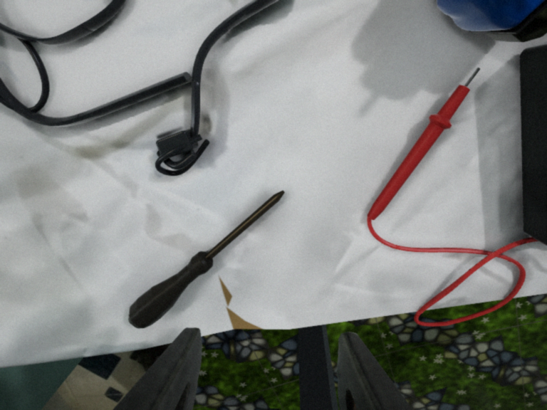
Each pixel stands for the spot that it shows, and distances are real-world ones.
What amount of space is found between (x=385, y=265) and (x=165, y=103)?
0.196 m

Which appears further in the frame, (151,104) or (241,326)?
(241,326)

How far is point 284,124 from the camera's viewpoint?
0.184m

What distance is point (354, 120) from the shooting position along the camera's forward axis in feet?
0.592

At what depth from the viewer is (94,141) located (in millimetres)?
196

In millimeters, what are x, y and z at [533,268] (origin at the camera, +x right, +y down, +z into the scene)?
(194, 48, 210)

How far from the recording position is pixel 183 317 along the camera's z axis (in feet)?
0.816

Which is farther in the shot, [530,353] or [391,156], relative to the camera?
[530,353]

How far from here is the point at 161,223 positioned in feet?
0.709

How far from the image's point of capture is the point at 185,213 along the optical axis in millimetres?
212

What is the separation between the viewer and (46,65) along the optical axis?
0.590ft

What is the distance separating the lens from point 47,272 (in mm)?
240

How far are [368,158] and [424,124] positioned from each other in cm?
3.9

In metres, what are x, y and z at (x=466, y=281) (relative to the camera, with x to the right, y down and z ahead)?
(0.149, 0.059, 0.218)

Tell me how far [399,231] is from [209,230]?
142 millimetres

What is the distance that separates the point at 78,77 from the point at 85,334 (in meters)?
0.225

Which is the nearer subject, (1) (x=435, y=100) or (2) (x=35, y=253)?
(1) (x=435, y=100)
